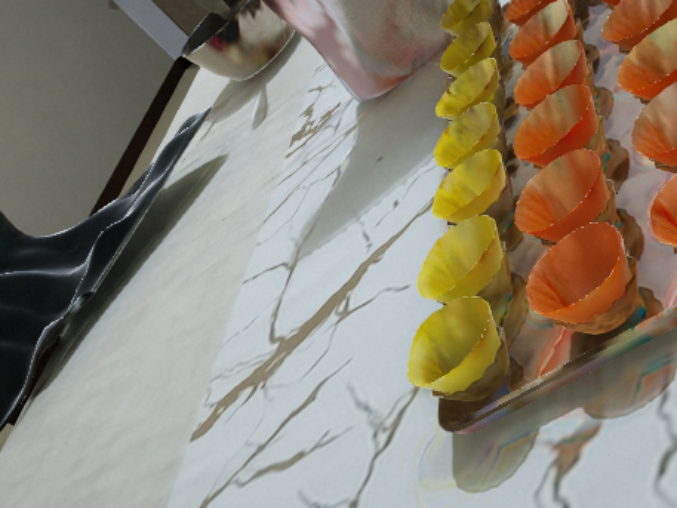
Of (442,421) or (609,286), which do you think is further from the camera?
(442,421)

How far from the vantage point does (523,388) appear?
366 millimetres

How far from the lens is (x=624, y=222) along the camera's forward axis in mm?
399

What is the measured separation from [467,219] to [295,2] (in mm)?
308

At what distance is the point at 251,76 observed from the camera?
3.409 feet

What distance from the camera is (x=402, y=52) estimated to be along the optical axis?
0.70 meters

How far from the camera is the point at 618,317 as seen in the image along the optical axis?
0.35 metres

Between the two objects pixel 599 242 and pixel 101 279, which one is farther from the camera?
pixel 101 279

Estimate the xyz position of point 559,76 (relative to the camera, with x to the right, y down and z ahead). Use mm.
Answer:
(112, -90, 504)

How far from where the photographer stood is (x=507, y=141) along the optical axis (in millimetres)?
520

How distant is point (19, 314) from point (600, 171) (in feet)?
2.29

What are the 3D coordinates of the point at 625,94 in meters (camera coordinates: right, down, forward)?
(0.136, -0.075, 0.466)

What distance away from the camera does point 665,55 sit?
1.436ft

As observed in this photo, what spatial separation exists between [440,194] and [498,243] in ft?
0.24

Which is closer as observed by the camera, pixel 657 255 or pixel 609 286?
pixel 609 286

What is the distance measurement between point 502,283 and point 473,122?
5.27 inches

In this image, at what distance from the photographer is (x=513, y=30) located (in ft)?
2.01
